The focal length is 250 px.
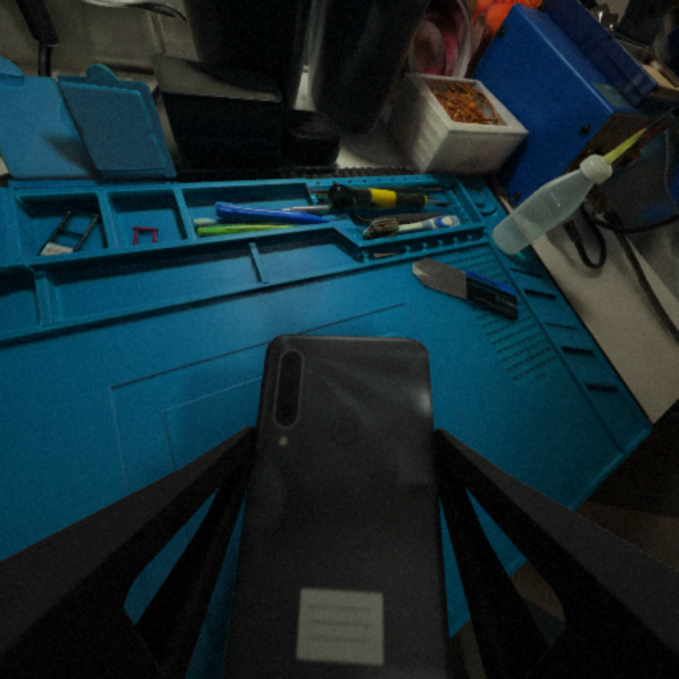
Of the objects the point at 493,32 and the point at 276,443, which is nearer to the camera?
the point at 276,443

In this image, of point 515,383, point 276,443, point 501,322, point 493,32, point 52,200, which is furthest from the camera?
point 493,32

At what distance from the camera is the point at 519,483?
0.065 metres

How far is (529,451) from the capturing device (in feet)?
0.623

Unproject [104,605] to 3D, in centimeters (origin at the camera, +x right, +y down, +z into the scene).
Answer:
(-4.0, 4.6, 4.3)

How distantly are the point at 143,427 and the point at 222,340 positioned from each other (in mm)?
59

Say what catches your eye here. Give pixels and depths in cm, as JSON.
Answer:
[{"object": "white box", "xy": [454, 143], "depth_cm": 24.3}, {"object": "translucent squeeze bottle", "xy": [524, 227], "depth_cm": 23.7}, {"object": "compartment lid", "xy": [117, 134], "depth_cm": 15.3}, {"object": "soldering iron stand", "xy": [622, 43], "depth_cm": 24.0}, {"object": "dark phone", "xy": [320, 581], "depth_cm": 8.8}, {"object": "small black rounded box", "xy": [305, 129], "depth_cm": 21.6}]

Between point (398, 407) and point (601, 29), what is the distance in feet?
1.365

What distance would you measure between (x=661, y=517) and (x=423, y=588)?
659 mm

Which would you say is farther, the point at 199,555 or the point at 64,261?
the point at 64,261

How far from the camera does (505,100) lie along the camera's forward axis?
0.932ft

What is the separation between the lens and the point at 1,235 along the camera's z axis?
133 millimetres

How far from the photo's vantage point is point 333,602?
86mm

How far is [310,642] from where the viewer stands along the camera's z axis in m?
0.083

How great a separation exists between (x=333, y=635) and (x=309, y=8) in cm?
34.2

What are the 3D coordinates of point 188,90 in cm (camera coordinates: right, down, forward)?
(-9.5, -15.7, 15.9)

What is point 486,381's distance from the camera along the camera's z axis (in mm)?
202

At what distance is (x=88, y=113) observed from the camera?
145mm
